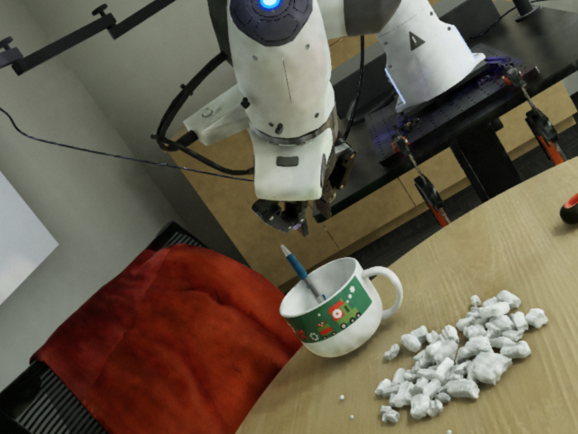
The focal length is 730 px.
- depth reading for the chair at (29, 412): 89.9 centimeters
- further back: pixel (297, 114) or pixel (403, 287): pixel (403, 287)
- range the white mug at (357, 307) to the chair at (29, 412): 42.2 centimeters
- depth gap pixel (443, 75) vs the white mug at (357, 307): 39.2 centimeters
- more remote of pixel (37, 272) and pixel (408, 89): pixel (37, 272)
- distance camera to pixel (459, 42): 130.0 centimeters
